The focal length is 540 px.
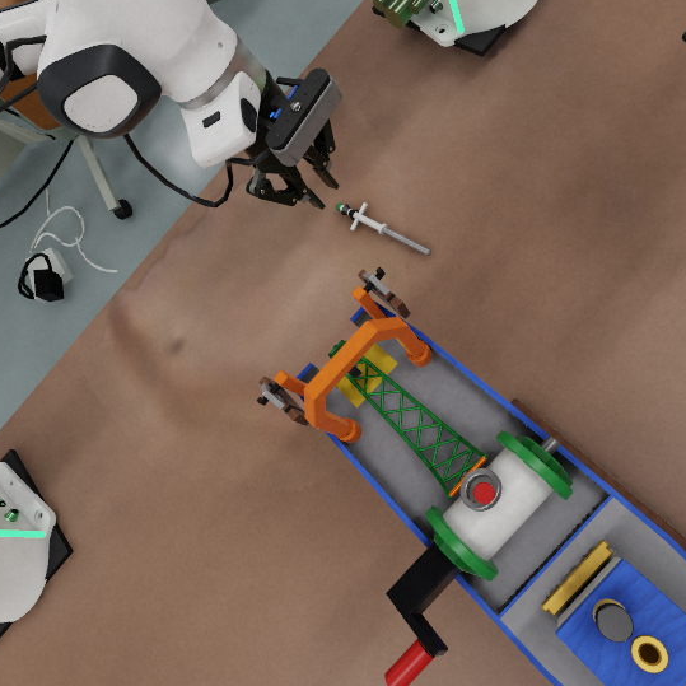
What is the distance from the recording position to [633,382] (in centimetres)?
56.1

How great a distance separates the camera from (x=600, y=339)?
0.584 metres

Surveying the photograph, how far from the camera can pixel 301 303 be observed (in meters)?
0.724

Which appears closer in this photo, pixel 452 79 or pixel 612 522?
pixel 612 522

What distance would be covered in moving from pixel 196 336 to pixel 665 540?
603mm

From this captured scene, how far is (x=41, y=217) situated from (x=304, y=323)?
1.866 meters

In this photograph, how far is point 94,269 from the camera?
1.911 m

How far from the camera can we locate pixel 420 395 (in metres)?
0.432

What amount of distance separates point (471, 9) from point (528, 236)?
29.8cm

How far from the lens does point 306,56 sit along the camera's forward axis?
185.5cm

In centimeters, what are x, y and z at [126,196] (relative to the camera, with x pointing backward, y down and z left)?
(-196.5, -54.4, 80.4)

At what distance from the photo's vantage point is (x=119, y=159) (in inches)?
80.35

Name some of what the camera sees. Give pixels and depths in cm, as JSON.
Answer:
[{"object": "green lattice strip", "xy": [485, 472], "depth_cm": 34.7}, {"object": "crank", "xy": [414, 582], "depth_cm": 35.2}, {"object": "boat superstructure", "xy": [662, 652], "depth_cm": 28.5}, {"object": "drum", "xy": [453, 526], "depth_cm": 34.6}, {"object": "gantry", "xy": [341, 429], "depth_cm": 41.0}, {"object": "mast", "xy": [344, 210], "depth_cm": 72.4}]

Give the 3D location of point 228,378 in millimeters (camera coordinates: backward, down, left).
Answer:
(-730, 48, 155)

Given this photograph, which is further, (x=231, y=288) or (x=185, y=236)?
(x=185, y=236)

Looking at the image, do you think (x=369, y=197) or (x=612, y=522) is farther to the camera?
(x=369, y=197)

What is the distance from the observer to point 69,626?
0.705 meters

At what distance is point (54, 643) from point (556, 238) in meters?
0.807
